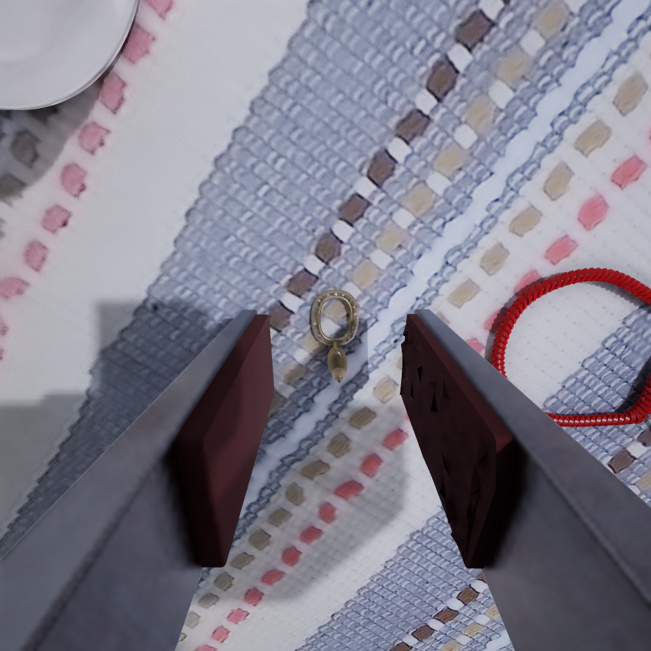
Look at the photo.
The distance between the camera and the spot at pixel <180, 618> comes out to 36 millimeters.
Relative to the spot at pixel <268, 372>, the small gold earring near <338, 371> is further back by 26 millimeters.
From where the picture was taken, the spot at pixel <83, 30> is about 74 millimeters away.
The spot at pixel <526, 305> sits 96 millimeters from the camera.
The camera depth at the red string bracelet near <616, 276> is 92 millimeters.
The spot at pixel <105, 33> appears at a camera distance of 77 millimeters.
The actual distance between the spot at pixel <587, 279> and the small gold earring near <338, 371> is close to 77 millimeters.
